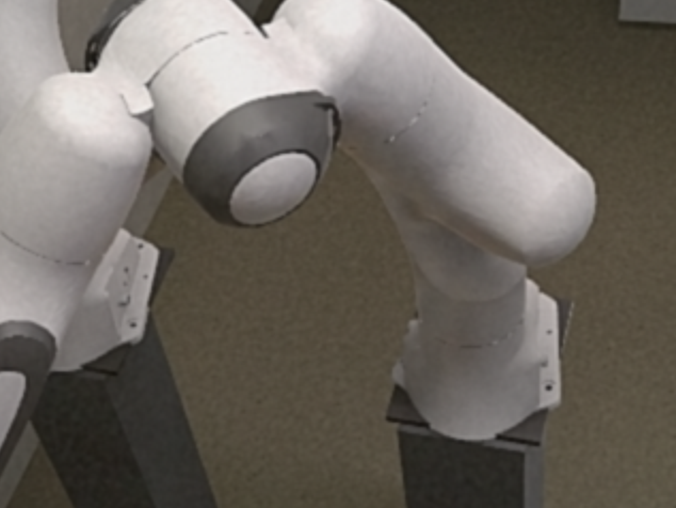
Tell me the distance from the viewpoint to the surface at (97, 131). Give it in feet. -> About 2.8 feet.
Give me the depth of the surface at (470, 331). Give it in feet. -> About 4.2 feet.
Which object lies further away from the lens, the surface at (90, 246) or the surface at (316, 361)? -> The surface at (316, 361).
What depth does the camera see the surface at (297, 398) at, in feet? -> About 8.3 feet.
Which is closer to the camera if you compare the surface at (393, 237) and the surface at (444, 372)? -> The surface at (444, 372).
